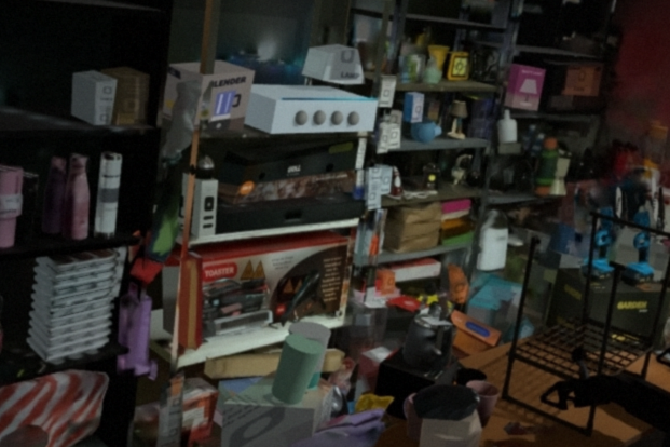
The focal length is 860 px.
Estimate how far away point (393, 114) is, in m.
3.670
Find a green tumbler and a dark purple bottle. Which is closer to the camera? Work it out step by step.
Green tumbler: at (302, 350), depth: about 188.9 cm
Dark purple bottle: at (51, 204), depth: about 261.9 cm
Compare the depths: 188.9 < 261.9
Closer to the camera: green tumbler
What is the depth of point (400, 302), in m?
3.696
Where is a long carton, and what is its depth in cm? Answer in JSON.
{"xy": [231, 370], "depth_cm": 308.4}
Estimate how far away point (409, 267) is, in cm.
405.7
